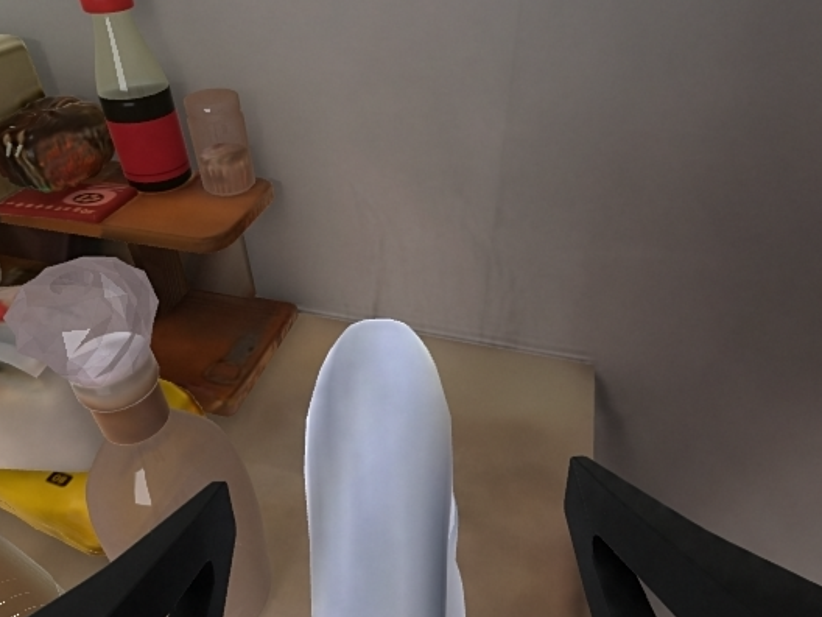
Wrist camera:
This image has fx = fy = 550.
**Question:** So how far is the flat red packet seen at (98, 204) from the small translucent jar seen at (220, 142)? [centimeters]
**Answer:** ~10.3 centimetres.

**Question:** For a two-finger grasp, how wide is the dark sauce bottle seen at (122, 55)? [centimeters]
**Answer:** ~5.2 centimetres.

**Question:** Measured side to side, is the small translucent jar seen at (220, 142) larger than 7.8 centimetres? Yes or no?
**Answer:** No.

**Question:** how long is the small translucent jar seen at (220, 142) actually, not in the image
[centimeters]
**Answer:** ~7.7 centimetres.

